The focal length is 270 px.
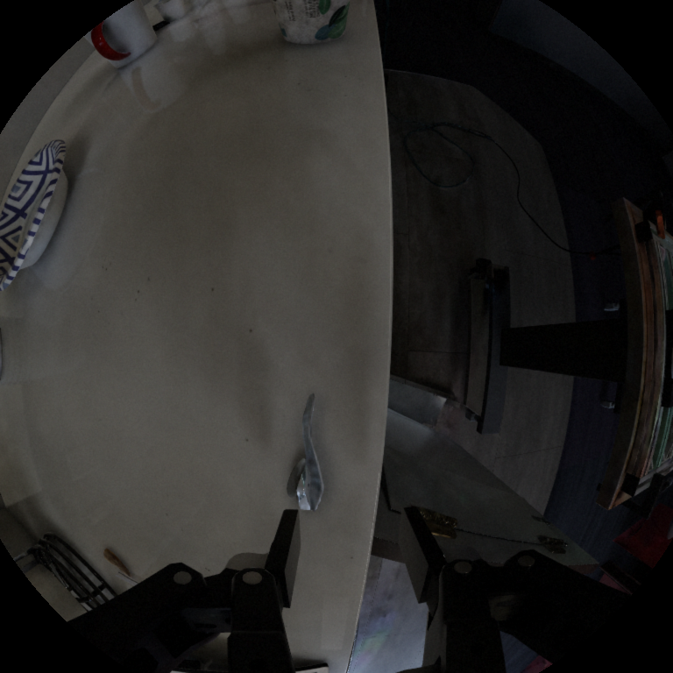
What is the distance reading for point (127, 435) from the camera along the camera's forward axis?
5.14 inches

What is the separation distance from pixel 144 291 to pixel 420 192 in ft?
3.81

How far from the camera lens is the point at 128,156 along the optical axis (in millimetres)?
137

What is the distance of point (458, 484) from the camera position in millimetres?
336

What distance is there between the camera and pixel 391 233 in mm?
132

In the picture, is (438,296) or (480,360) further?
(438,296)

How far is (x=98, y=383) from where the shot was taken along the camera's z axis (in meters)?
0.13

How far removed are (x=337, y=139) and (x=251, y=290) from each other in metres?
0.11

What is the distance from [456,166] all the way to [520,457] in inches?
55.24

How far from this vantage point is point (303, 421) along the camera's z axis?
0.422 feet

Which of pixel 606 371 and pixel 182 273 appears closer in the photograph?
pixel 182 273

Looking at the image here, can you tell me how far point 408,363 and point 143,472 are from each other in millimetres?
949

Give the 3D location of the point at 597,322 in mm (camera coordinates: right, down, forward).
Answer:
(568, -30, 394)

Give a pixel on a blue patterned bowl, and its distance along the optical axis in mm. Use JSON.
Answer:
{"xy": [44, 242], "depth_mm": 128}

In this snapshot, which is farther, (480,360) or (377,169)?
(480,360)

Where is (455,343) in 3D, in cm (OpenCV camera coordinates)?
(46.5, 2.9, 99.0)

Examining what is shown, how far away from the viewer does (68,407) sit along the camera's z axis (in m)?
0.13

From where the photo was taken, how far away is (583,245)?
3.275 ft
